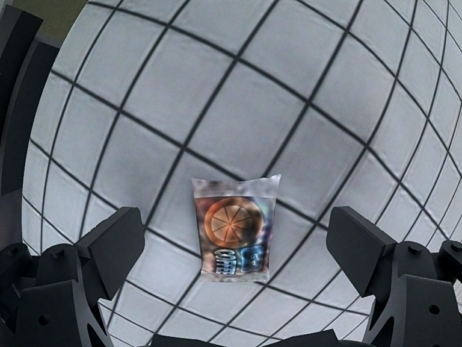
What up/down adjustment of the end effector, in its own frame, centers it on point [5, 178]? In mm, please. up 15 millimetres
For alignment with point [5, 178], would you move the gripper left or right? left
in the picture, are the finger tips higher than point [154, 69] no
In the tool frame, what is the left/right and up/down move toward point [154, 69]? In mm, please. left 38 millimetres; up 72 millimetres
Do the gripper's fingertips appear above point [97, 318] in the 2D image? yes
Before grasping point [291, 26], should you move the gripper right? yes
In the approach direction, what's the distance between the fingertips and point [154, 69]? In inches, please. roughly 0.3 inches
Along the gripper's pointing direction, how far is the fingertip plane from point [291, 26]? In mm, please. roughly 8 millimetres
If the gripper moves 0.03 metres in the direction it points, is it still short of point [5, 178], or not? no
